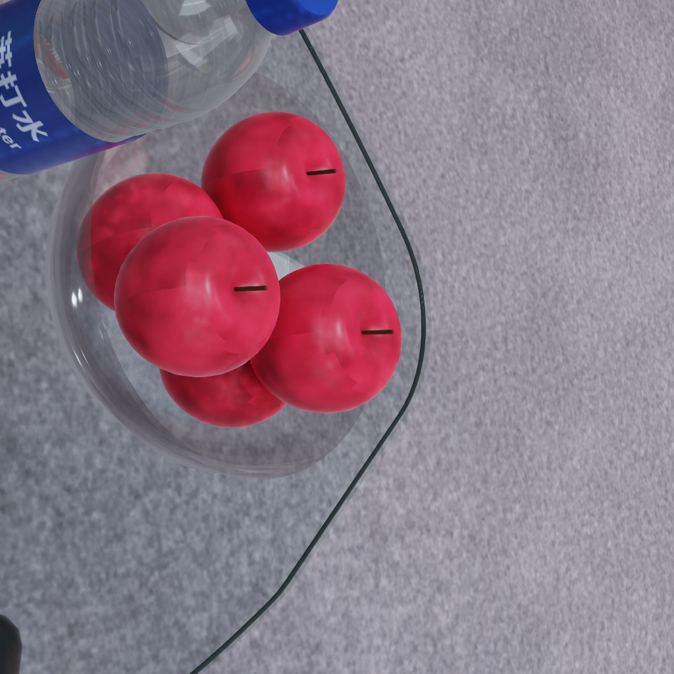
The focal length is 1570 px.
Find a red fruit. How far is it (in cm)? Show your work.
Position in the image: (176, 320)
Endpoints: (114, 296), (280, 296)
Span in the image = 280 - 114 = 166 px
Real span ~ 6.9 cm
Depth = focal length * real span / span in the image = 1570 * 6.9 / 166 = 65.3 cm
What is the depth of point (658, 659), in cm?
179.3
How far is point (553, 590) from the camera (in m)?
1.656
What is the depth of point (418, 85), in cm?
160.0
